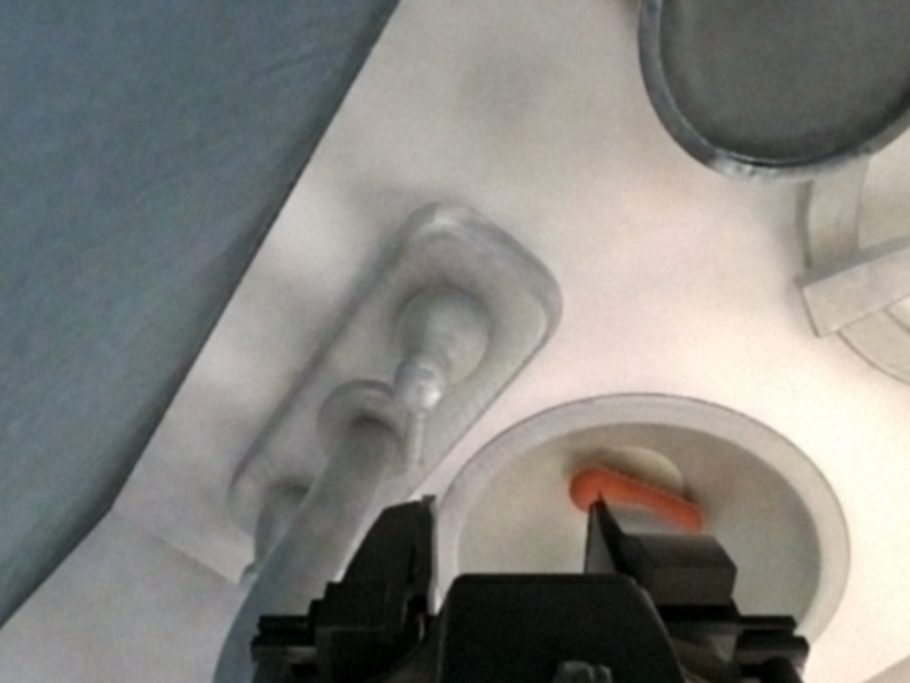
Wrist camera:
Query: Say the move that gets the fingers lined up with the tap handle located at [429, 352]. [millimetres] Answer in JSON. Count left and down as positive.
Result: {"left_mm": 21, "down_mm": -24}
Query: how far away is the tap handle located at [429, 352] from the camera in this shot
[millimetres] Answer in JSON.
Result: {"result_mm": 214}
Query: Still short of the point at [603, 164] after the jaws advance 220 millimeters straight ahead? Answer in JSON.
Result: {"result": false}
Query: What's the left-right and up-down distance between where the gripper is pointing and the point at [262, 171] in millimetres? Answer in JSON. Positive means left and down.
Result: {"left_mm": 64, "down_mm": -71}
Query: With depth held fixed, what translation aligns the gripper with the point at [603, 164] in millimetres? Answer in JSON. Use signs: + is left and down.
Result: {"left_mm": -30, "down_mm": -69}
